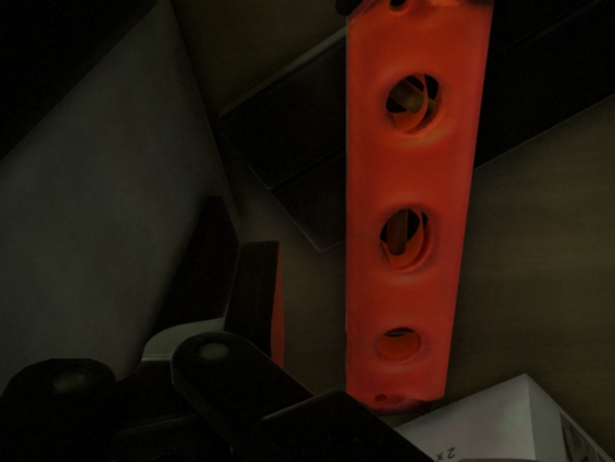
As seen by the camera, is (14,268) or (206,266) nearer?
(14,268)

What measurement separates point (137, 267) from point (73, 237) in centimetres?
3.5

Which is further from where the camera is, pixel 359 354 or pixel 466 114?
pixel 359 354

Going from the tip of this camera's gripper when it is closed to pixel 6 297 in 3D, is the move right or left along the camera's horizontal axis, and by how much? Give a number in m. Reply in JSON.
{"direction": "left", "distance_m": 0.094}

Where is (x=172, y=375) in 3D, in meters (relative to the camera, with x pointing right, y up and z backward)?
(-0.018, -0.019, -0.115)

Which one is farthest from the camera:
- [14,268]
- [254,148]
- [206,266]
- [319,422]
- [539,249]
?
[539,249]

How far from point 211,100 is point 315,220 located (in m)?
0.06

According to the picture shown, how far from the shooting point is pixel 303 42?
0.29m

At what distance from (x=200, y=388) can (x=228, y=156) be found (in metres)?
0.22

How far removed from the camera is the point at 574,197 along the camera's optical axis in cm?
31.1

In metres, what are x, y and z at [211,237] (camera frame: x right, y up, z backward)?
(-0.032, -0.002, -0.286)

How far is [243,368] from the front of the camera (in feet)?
0.36

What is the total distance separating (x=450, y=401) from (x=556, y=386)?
0.04m

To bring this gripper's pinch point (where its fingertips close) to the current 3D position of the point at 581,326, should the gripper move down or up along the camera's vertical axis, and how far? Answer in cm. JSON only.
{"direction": "down", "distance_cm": 3.1}

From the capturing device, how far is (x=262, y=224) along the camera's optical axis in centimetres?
33.6

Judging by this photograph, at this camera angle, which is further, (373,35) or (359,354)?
(359,354)

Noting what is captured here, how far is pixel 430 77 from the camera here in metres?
0.28

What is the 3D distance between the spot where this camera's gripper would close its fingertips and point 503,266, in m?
0.17

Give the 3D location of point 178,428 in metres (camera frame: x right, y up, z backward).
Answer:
(-0.017, -0.026, -0.112)

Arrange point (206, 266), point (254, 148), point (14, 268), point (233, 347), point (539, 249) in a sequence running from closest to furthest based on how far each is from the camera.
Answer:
point (233, 347)
point (14, 268)
point (206, 266)
point (254, 148)
point (539, 249)

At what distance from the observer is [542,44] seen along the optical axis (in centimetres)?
26.4

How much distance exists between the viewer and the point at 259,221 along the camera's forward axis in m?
0.34

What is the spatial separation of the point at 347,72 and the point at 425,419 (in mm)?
184

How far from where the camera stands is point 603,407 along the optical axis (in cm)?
36.6

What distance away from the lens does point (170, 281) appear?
0.857 ft

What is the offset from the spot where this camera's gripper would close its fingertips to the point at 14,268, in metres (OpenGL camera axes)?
(-0.094, -0.001, -0.012)

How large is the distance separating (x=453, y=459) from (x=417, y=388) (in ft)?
0.10
